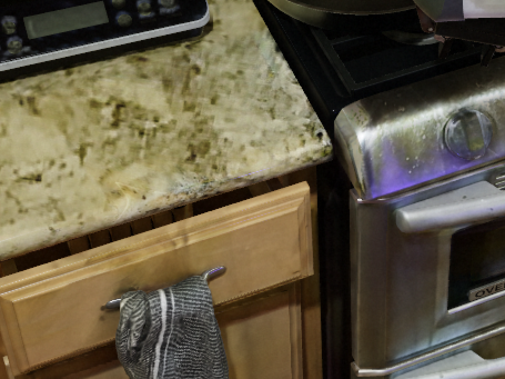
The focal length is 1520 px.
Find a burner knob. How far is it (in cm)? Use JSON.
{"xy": [463, 132], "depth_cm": 153.2}
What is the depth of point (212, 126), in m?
1.533
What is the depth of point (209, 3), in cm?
167.0
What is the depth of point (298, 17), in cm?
158.6
